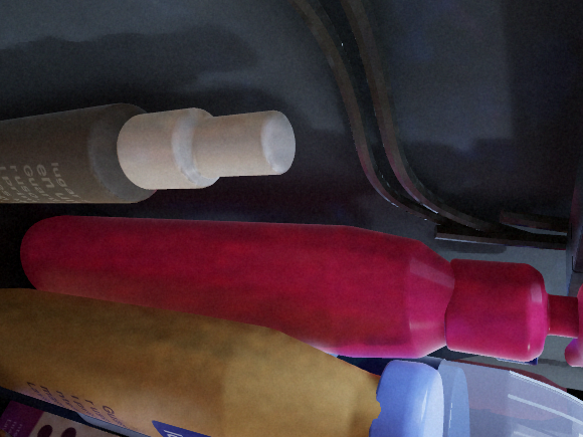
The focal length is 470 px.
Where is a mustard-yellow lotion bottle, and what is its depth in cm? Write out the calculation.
Pixel: (90, 364)
Edges: (146, 434), (183, 312)
Size in the image = √((183 − 146)² + (434 − 312)²) = 127 px
True size ≈ 4.2 cm
Distance from the camera = focal length × true size / size in the image = 470 × 4.2 / 127 = 15.5 cm
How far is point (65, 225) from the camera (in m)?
0.23
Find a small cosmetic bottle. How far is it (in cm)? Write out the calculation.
Pixel: (38, 152)
Edges: (52, 112), (52, 202)
Size in the image = 202 − 112 = 90 px
True size ≈ 3.1 cm
Distance from the camera = focal length × true size / size in the image = 470 × 3.1 / 90 = 16.2 cm
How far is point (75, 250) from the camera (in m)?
0.21
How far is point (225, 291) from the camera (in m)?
0.18
